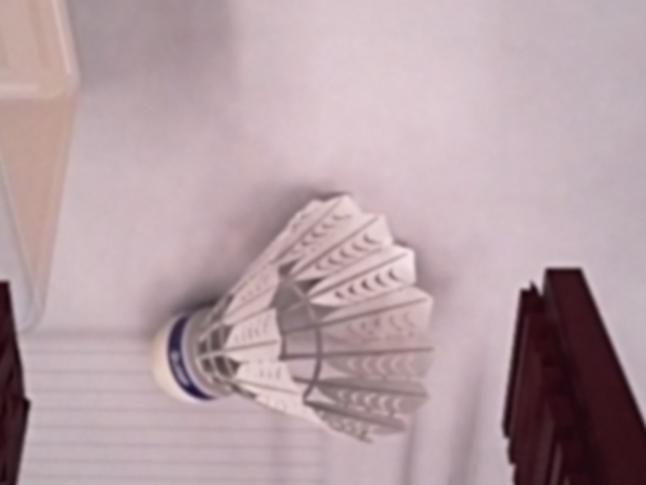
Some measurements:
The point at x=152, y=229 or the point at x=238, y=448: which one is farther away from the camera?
point at x=238, y=448
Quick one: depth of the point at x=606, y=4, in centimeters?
30.6
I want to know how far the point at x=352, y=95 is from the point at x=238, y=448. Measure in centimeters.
16.1
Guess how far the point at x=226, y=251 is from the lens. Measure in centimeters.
37.2
